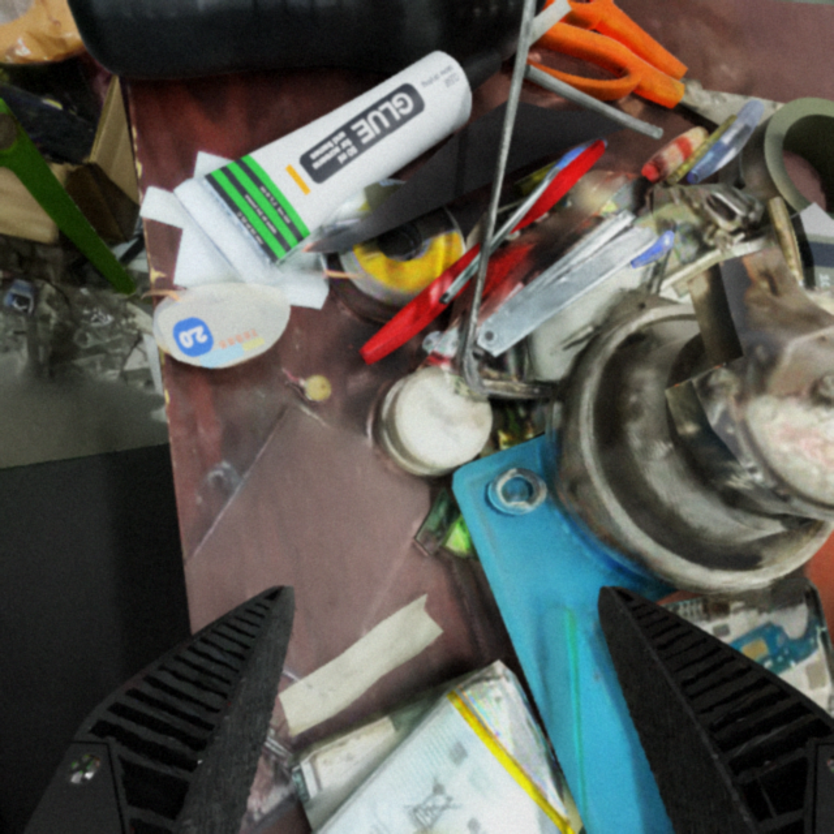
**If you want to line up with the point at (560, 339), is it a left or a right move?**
I'm going with right.

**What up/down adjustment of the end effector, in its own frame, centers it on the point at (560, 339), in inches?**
You'd move 1.5 inches up.

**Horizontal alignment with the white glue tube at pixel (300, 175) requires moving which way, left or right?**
That's left.

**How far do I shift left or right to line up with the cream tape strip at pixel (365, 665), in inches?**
Approximately 1.0 inches to the left.

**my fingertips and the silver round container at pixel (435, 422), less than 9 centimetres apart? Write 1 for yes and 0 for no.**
1

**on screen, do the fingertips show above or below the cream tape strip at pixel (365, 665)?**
In the photo, the fingertips are above the cream tape strip at pixel (365, 665).

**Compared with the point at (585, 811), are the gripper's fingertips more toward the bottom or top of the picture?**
The gripper's fingertips are nearer the top of the picture than the point at (585, 811).

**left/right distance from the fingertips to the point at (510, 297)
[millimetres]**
I'd say 27 millimetres to the right.

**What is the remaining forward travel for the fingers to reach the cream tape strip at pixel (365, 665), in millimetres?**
16 millimetres.

